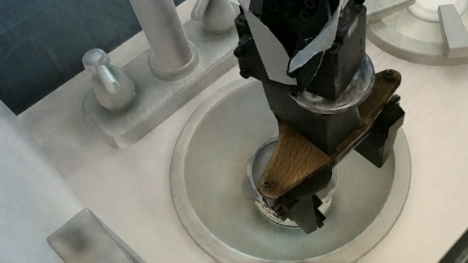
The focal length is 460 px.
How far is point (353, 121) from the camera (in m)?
0.227
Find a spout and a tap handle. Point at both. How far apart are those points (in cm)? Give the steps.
Spout: pixel (163, 32), depth ≈ 21.7 cm
Tap handle: pixel (215, 7), depth ≈ 34.6 cm
Offset in the image plane ≈ 4.4 cm
Depth offset = 34.6 - 21.7 = 12.9 cm
Total distance = √(offset in the image plane² + depth offset²) = √(4.4² + 12.9²) = 13.6 cm
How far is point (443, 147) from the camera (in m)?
0.299
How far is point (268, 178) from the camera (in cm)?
22.7
